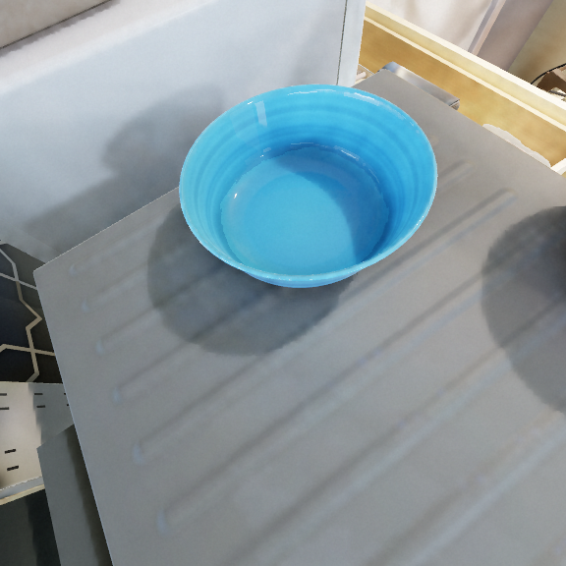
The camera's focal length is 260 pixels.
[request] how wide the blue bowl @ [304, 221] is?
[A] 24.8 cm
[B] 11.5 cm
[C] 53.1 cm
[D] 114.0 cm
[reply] [B] 11.5 cm
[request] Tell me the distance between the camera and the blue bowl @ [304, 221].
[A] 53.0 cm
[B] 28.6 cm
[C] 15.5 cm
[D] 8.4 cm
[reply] [C] 15.5 cm
